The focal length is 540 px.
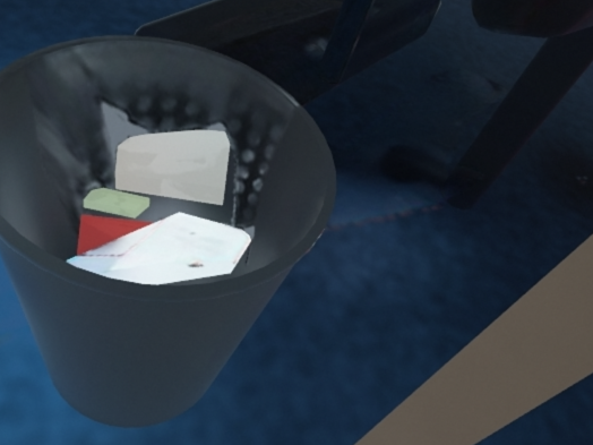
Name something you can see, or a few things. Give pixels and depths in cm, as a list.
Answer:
- waste basket [123,291]: 26.8 cm

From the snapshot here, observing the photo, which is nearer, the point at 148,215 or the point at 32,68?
the point at 32,68

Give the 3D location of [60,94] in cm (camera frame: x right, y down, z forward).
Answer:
(-17.5, -9.5, 39.5)

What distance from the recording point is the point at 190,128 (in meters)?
0.467

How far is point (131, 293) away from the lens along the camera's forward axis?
0.269 m

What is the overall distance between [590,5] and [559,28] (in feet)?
0.078

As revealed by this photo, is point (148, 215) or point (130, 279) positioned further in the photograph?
point (148, 215)

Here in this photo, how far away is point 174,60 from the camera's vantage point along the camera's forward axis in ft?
1.388

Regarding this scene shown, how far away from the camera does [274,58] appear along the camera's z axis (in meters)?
0.593

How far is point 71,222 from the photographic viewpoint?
1.602ft

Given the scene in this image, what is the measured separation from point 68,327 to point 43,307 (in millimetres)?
19

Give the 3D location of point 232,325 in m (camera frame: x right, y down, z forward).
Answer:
(-0.042, 0.068, 0.352)

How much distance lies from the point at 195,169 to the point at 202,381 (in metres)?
0.176

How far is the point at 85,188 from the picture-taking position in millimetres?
476

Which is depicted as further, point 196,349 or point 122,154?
point 122,154

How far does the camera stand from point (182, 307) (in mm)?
293

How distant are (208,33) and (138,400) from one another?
1.270ft

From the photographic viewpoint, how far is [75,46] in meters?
0.381
